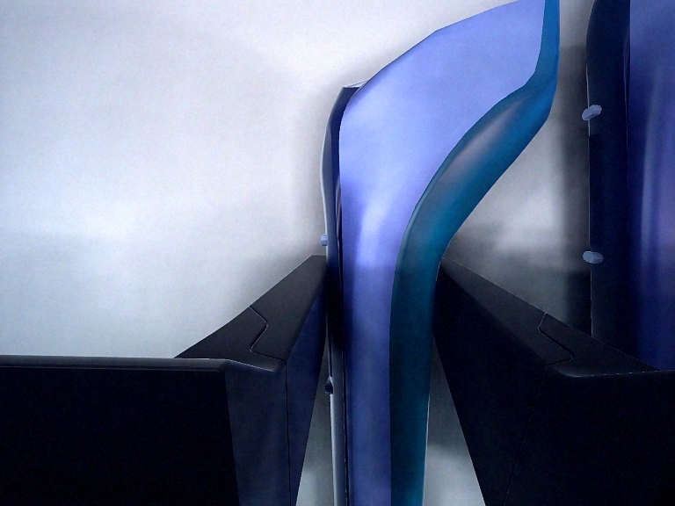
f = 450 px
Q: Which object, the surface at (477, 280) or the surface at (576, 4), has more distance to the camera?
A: The surface at (576, 4).
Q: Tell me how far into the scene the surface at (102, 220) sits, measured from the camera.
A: 12 cm.
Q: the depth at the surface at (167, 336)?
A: 12 cm.
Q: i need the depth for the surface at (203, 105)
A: 12 cm.
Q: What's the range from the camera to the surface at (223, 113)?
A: 12 cm.
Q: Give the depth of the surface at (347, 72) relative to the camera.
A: 12 cm.
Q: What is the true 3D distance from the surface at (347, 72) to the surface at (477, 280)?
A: 6 cm.
